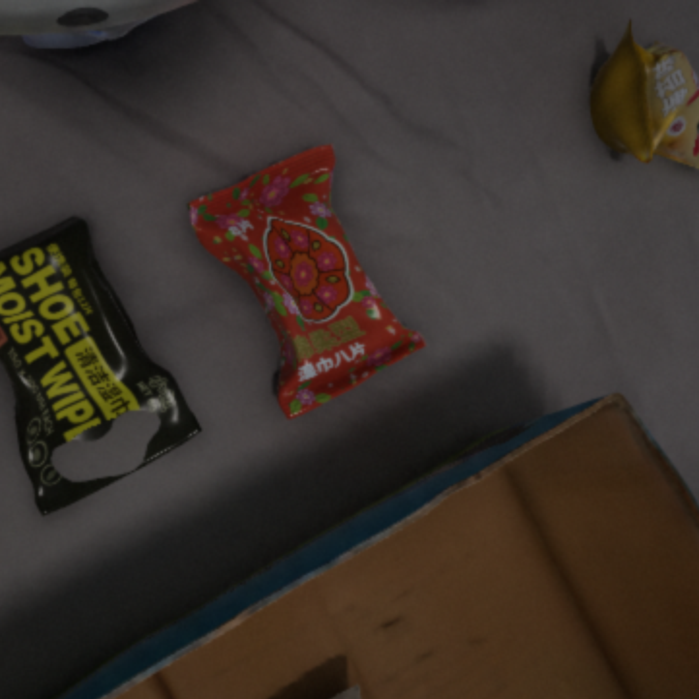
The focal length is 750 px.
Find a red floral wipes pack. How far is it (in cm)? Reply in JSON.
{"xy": [343, 347], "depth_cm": 36.2}
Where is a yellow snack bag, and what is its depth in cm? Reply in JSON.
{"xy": [663, 121], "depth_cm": 41.9}
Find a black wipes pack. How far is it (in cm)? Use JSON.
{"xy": [4, 301], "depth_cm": 34.1}
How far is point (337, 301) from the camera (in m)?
0.370
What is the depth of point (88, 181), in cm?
38.1
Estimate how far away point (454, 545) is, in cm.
38.7
